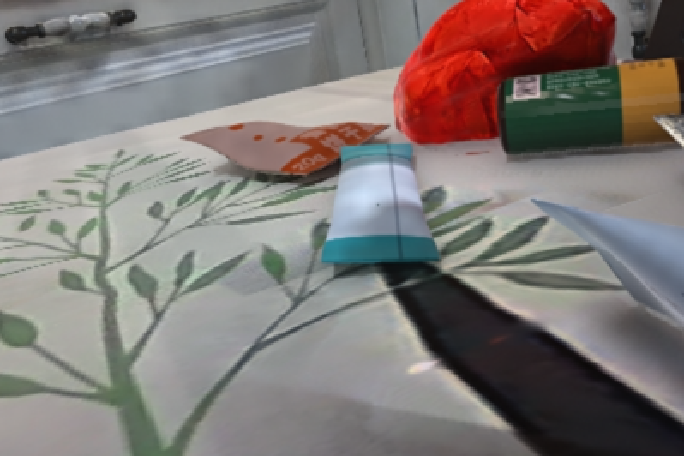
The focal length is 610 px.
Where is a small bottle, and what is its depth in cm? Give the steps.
Pixel: (566, 112)
Endpoints: (597, 67), (605, 149)
Apparent span = sqrt((605 - 597)^2 + (149 - 67)^2) = 82 px
Real span: about 2.4 cm
Distance = focal length * real span / apparent span = 610 * 2.4 / 82 = 17.9 cm
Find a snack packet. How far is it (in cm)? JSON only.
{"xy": [299, 144], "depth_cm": 22.3}
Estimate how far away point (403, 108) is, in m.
0.222
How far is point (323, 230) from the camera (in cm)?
16.6
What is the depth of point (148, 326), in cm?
12.9
